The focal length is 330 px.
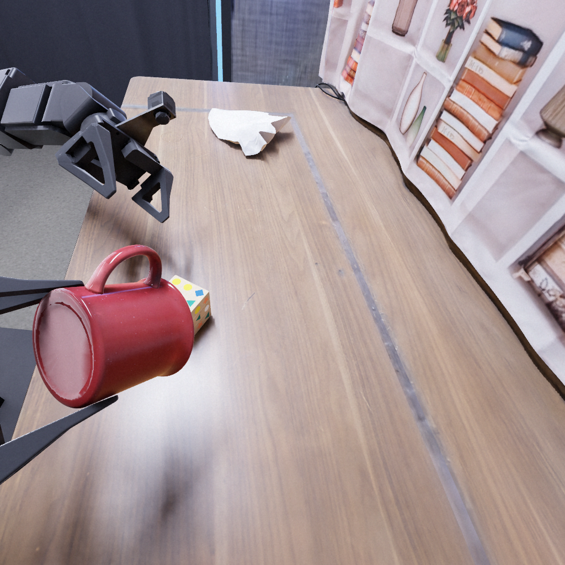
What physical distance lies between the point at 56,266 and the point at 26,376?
759mm

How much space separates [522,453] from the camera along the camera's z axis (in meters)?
0.41

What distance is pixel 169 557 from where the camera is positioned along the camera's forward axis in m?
0.31

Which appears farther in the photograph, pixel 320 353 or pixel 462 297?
pixel 462 297

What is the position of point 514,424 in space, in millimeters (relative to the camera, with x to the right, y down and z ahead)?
(306, 187, 431)

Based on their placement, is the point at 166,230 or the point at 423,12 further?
the point at 423,12

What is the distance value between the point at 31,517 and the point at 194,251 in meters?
0.39

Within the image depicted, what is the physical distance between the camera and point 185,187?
2.215 feet

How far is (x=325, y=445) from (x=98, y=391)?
0.906ft

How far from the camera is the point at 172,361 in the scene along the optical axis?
0.851 ft

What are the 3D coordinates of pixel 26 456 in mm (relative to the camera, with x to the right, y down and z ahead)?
(-143, 98, 183)

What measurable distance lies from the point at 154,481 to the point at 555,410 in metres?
0.52

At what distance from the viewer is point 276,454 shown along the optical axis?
376 millimetres

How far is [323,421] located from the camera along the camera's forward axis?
0.41 meters

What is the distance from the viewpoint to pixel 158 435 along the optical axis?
0.38 metres

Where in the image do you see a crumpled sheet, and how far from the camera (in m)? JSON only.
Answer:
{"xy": [243, 122], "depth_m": 0.818}

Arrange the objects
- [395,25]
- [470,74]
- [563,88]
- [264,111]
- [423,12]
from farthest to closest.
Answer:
[264,111], [395,25], [423,12], [470,74], [563,88]

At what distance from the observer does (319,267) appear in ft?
1.88

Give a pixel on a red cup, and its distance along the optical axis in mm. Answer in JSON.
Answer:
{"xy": [89, 323], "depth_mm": 202}
